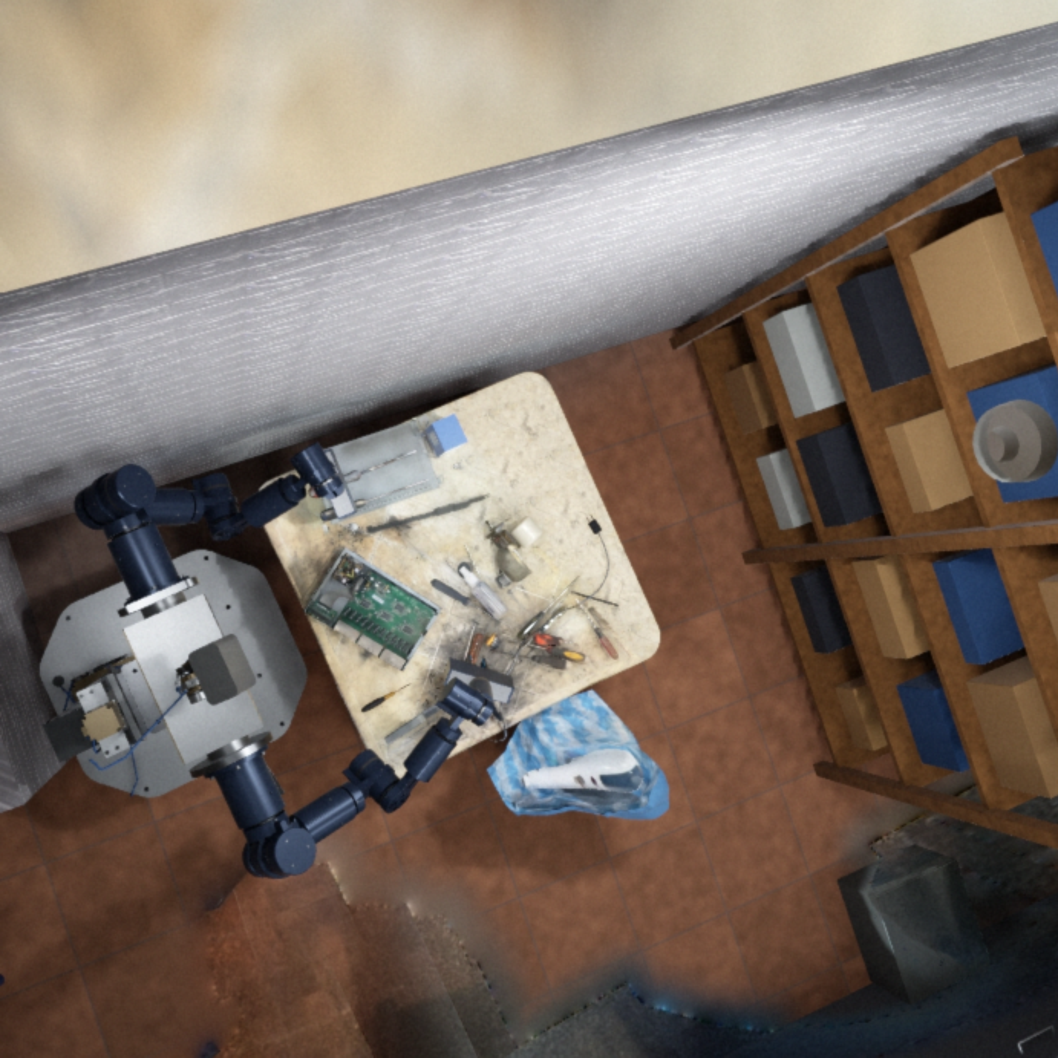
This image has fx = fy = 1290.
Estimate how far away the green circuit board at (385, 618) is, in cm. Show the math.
Physical size ≈ 16.7 cm
Edges: (366, 649), (402, 591)
Size in pixels = sqrt((402 - 366)^2 + (649 - 591)^2) = 68 px
Distance = focal length * physical size / size in pixels = 1290 * 16.7 / 68 = 316.8 cm
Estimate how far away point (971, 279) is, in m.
2.662
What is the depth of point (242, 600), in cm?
336.9
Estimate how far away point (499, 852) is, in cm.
387.9
